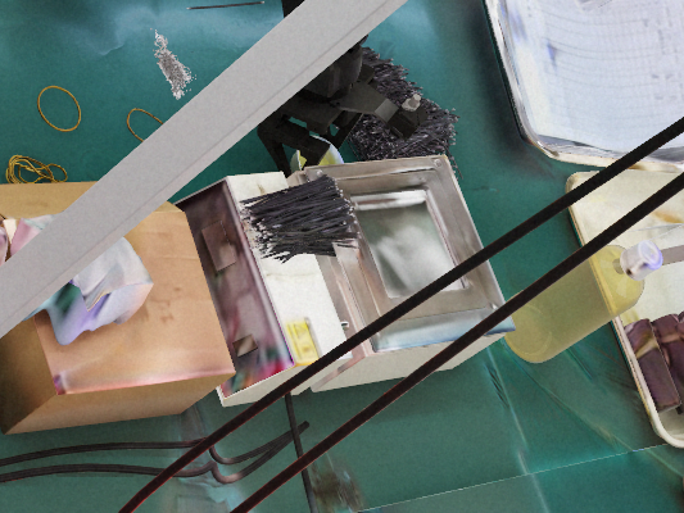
How far away from the viewer does the shiny tray at (562, 153) sit in metres? Digits only.
Answer:
2.45
How far away from the viewer does the surface at (522, 68) sit in metres? Digits only.
Answer:
2.54
How far away from the viewer does the surface at (181, 280) sit in metres? Digits only.
Answer:
2.02
How far away from the viewer does the surface at (481, 304) sit in metres? Digits only.
Answer:
2.19
How far away from the viewer does the surface at (407, 235) sit in metres? Digits only.
Answer:
2.18
How far away from the viewer does the surface at (280, 334) sit in metres? Digits only.
Answer:
2.05
I want to know how far the surface at (421, 149) is from the camera. Give it in metres. Digits only.
Answer:
2.36
